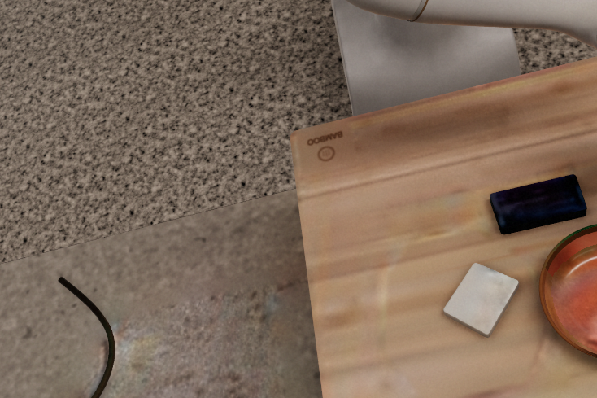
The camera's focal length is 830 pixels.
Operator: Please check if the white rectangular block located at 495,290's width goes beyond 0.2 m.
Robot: No
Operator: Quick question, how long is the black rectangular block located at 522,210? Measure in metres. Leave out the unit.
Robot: 0.13
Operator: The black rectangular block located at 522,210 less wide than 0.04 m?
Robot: No
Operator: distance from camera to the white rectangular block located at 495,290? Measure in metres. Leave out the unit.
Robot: 1.23
